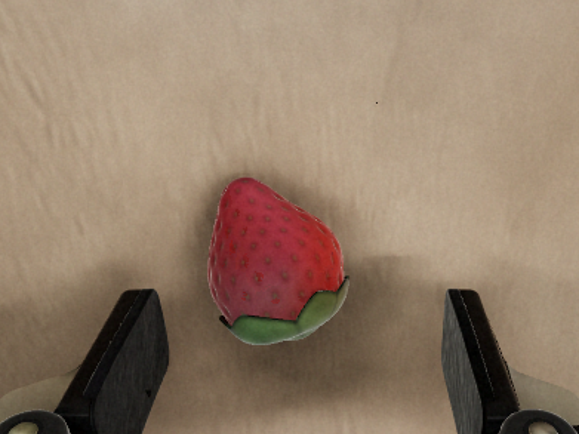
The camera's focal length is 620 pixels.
Between the spot at pixel <517, 430> and the strawberry at pixel <252, 276>, the greater distance from the camera belongs to the strawberry at pixel <252, 276>.
Between the spot at pixel <513, 194> and the spot at pixel <162, 298>, the greater distance from the camera belongs to the spot at pixel <162, 298>.
Between the spot at pixel <477, 325> and the spot at pixel <430, 222>, the greater distance from the camera belongs to the spot at pixel <430, 222>.
The z-distance from the camera to the spot at pixel <176, 51> is 13.0 cm.
The spot at pixel <296, 91> appears at a camera distance of 13.6 cm.
